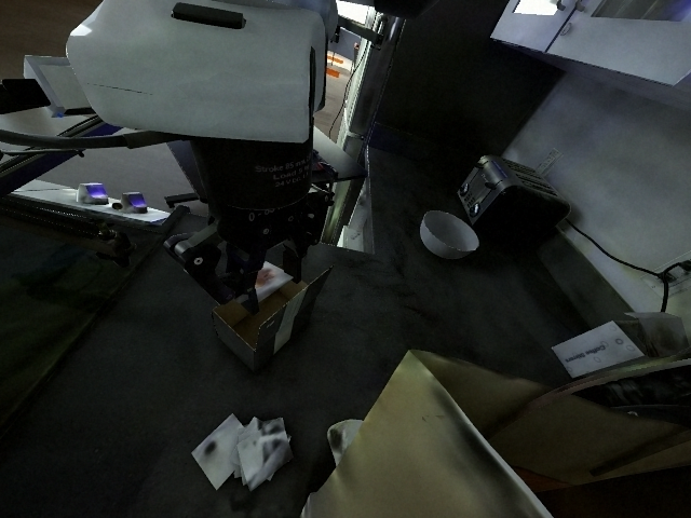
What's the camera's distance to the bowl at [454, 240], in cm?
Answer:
75.1
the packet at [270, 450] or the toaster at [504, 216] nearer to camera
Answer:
packet
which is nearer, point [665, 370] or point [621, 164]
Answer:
point [665, 370]
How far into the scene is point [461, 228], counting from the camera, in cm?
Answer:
73.9
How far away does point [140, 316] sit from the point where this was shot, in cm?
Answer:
37.9
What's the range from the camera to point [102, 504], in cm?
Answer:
25.1
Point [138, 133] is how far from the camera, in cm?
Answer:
10.9
